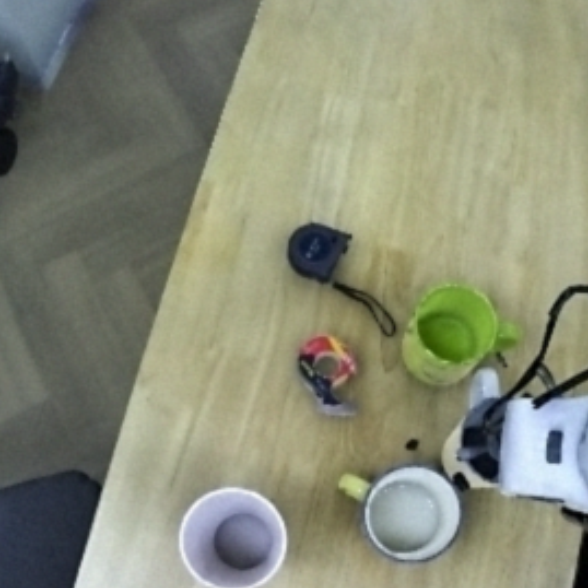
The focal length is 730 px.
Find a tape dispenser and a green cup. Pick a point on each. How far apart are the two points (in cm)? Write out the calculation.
Tape dispenser: pixel (344, 409), depth ≈ 73.3 cm
Green cup: pixel (447, 346), depth ≈ 76.9 cm
Difference in the image plane ≈ 13.0 cm
Depth difference = 76.9 - 73.3 = 3.6 cm
Distance = √(difference in the image plane² + depth difference²) = √(13.0² + 3.6²) = 13.5 cm
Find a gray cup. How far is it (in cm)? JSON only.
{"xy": [243, 532], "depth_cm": 68.9}
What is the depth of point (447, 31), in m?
0.979
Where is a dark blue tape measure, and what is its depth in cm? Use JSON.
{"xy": [318, 263], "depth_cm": 79.3}
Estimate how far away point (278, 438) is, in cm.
74.0
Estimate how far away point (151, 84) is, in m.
1.785
